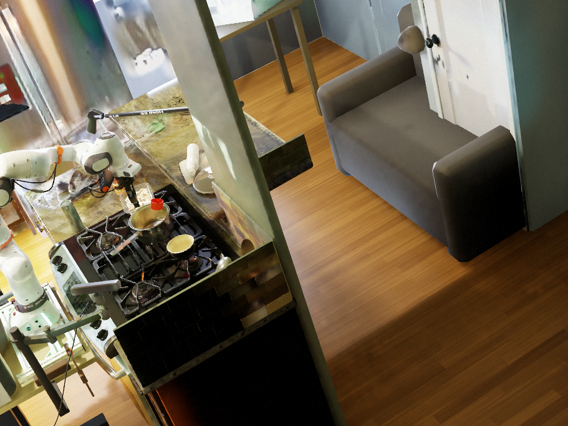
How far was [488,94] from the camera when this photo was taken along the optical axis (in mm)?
4464

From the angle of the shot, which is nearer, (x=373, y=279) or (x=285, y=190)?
(x=373, y=279)

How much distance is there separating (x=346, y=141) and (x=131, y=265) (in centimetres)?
179.6

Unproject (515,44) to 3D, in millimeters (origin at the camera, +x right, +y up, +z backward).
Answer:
(1045, 759, -4114)

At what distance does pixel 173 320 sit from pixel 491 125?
7.050 feet

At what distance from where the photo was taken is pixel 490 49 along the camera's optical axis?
4.24m

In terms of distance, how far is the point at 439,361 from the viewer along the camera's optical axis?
13.853 ft

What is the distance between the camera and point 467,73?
4.54 metres

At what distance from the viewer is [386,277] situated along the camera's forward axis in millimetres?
4758

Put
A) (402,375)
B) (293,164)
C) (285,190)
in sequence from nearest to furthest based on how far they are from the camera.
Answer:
(293,164) → (402,375) → (285,190)

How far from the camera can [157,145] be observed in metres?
4.23

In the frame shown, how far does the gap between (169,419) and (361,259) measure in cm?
177.2

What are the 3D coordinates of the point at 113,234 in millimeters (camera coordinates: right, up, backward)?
(-740, -95, -3973)

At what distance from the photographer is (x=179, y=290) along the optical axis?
3640 millimetres

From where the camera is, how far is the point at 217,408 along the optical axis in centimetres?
350.1

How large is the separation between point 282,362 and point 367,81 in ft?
7.23

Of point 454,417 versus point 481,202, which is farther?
point 481,202
